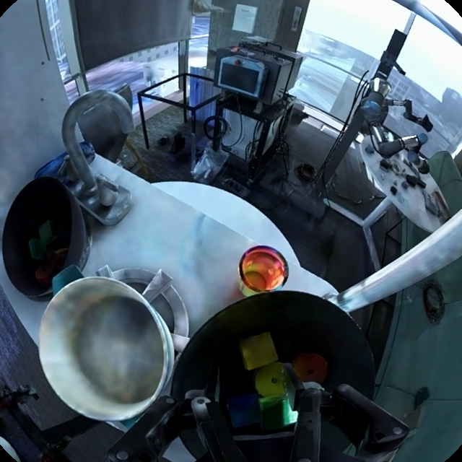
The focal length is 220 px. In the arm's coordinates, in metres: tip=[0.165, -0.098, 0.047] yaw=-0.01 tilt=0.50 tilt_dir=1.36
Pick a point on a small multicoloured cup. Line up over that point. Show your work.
Small multicoloured cup: at (260, 276)
Spot straight below the gripper: (243, 369)
Gap right in the image ≈ 0.030 m
Gap up in the image ≈ 0.109 m
Image right, in the arm's axes = (cos(yaw), sin(yaw)) = (cos(-0.01), sin(-0.01)) = (1.000, -0.010)
Image up, in the arm's axes = (-sin(yaw), cos(yaw)) = (0.010, 1.000)
Move = gap right × image right + gap up × image up = 0.030 × (1.000, -0.010) + 0.109 × (0.010, 1.000) = (0.031, 0.109) m
New position = tip + move = (0.165, -0.098) + (0.031, 0.109) = (0.196, 0.011) m
Length of the move = √(0.031² + 0.109²) = 0.113 m
Lined up before moving (within 0.02 m)? 0.113 ≥ 0.02, so no
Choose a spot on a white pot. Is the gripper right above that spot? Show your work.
White pot: at (129, 343)
Spot straight below the gripper: (243, 369)
Gap right in the image ≈ -0.115 m
Gap up in the image ≈ 0.018 m
Image right, in the arm's axes = (cos(yaw), sin(yaw)) = (cos(-0.01), sin(-0.01)) = (1.000, -0.010)
Image up, in the arm's axes = (-sin(yaw), cos(yaw)) = (0.010, 1.000)
Move = gap right × image right + gap up × image up = -0.115 × (1.000, -0.010) + 0.018 × (0.010, 1.000) = (-0.115, 0.019) m
New position = tip + move = (0.165, -0.098) + (-0.115, 0.019) = (0.050, -0.079) m
Length of the move = √((-0.115)² + 0.019²) = 0.117 m
Lined up (within 0.02 m)? 0.117 ≥ 0.02, so no
